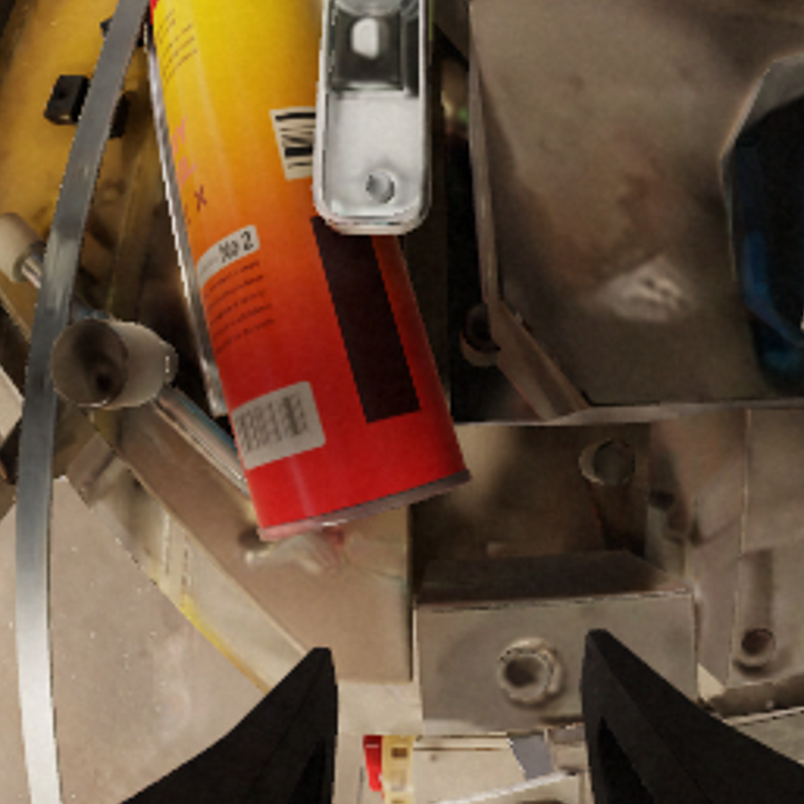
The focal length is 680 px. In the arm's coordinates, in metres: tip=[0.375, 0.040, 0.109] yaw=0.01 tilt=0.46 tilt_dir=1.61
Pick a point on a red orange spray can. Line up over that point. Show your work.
Red orange spray can: pixel (342, 433)
Spot straight below the gripper: (459, 537)
Offset right in the image ≈ -0.029 m
Offset up in the image ≈ 0.041 m
Image right, in the arm's axes = (cos(yaw), sin(yaw)) = (cos(0.01), sin(0.01)) = (1.000, 0.010)
Image up, in the arm's axes = (-sin(yaw), cos(yaw)) = (-0.010, 1.000)
Move = offset right · image right + offset up · image up = -0.029 · (1.000, 0.010) + 0.041 · (-0.010, 1.000) = (-0.029, 0.041) m
Target = tip + move = (0.375, 0.040) + (-0.029, 0.041) = (0.346, 0.081) m
Distance to move = √((-0.029)² + 0.041²) = 0.050 m
Lined up already (within 0.02 m)? 0.050 ≥ 0.02, so no
